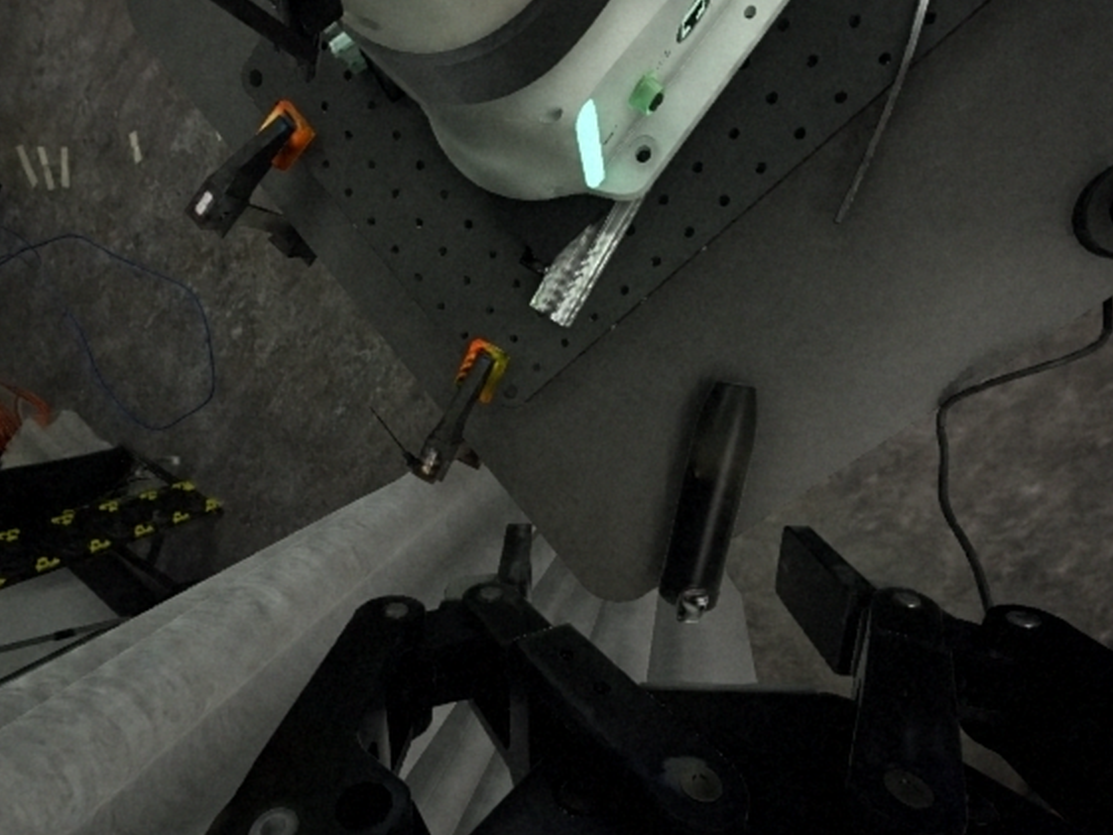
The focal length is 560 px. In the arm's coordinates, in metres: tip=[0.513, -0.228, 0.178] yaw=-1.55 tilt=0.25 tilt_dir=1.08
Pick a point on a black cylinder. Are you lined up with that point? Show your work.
Black cylinder: pixel (723, 437)
Going straight down, the gripper lands at: (662, 438)
Gap right in the picture ≈ 0.036 m
Gap up in the picture ≈ 0.007 m
Picture right, in the arm's axes = (cos(yaw), sin(yaw)) = (cos(-1.55), sin(-1.55)) = (0.021, -1.000)
Picture up, in the arm's axes = (-sin(yaw), cos(yaw)) = (1.000, 0.021)
Move = gap right × picture right + gap up × picture up = 0.036 × (0.021, -1.000) + 0.007 × (1.000, 0.021) = (0.008, -0.036) m
Target = tip + move = (0.513, -0.228) + (0.008, -0.036) = (0.521, -0.264) m
Distance to move = √(0.008² + (-0.036)²) = 0.037 m
Lined up (within 0.02 m)? 0.037 ≥ 0.02, so no
